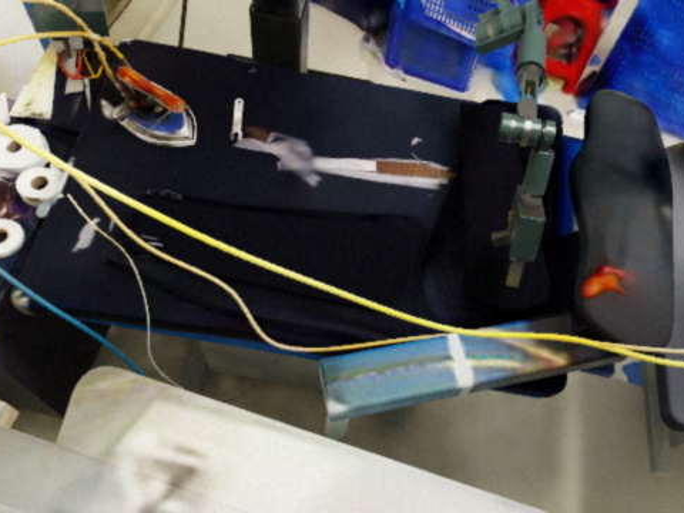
| depth order the light blue rectangular slab seen at x=355, y=382 vs the white tape roll seen at x=32, y=178 - farther | the white tape roll |
| the cream strip seen at x=39, y=90 depth | 1.54 meters |
| more distant of the point at x=443, y=137 / the blue plastic crate seen at x=423, y=56 | the blue plastic crate seen at x=423, y=56 |
| range to the point at x=489, y=401 | 1.99 meters |
| closer one (the point at x=555, y=448, the point at x=57, y=351) | the point at x=57, y=351 |
| line length the light blue rectangular slab seen at x=355, y=382 to the cream strip seen at x=39, y=90 | 1.07 meters |
| camera-to-point at x=435, y=472 distance | 1.87 meters |
